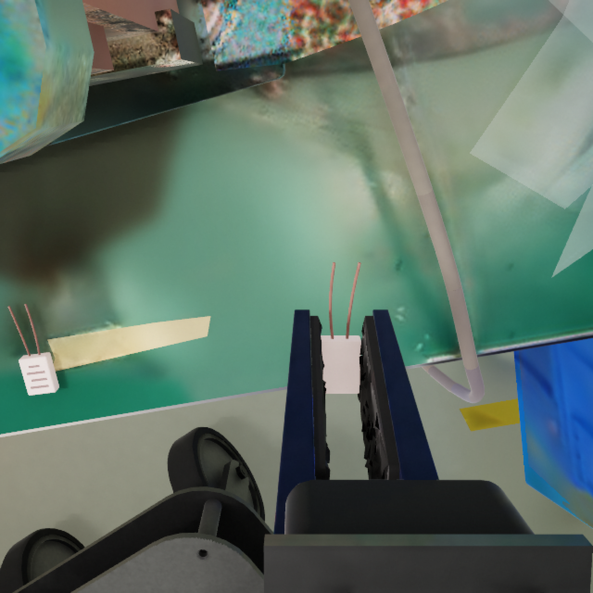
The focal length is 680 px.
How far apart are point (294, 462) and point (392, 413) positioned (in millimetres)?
23

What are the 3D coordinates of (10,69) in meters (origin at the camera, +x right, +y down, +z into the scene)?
(-0.024, -0.019, 0.056)

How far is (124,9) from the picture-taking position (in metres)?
0.134

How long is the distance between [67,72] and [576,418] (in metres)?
0.733

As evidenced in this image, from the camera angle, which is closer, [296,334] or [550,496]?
[296,334]

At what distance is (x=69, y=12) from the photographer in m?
0.063

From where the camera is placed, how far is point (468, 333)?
23.5 centimetres

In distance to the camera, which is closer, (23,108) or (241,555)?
(23,108)

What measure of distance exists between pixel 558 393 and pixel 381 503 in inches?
28.18

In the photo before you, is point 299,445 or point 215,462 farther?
point 215,462

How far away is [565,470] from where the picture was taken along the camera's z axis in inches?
30.01

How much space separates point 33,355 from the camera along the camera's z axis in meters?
0.248

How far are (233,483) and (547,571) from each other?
91.7 centimetres

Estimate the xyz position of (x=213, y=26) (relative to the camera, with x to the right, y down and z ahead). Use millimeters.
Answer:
(-24, -78, 197)

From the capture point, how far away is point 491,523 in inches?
2.48

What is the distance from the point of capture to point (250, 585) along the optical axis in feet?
2.334

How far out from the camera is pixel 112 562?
0.805 meters

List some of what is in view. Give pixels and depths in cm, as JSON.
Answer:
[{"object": "grey cable", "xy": [435, 229], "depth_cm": 21.7}]
